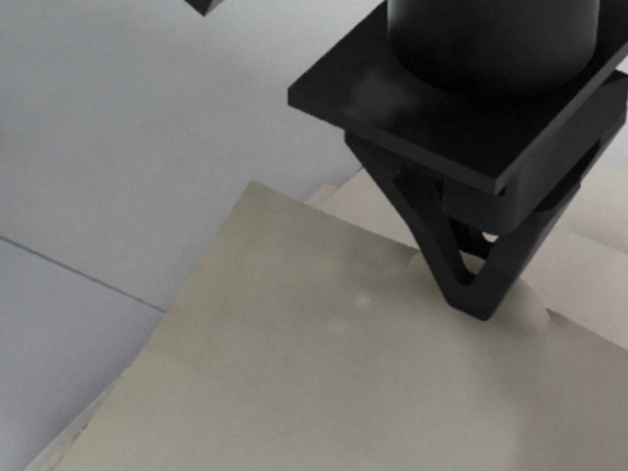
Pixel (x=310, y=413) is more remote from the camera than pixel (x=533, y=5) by 11.2 centimeters.
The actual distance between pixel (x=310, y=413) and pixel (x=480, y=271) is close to 7.2 centimeters.
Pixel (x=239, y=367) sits 74.0 centimeters from the camera.
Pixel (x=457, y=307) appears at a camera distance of 72.0 centimeters.
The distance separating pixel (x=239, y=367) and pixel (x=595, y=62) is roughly 16.1 centimeters.
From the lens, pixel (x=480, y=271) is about 69.9 centimeters away.
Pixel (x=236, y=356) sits 74.2 centimeters from the camera.
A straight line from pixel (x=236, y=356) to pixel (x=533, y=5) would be 17.8 centimeters long.
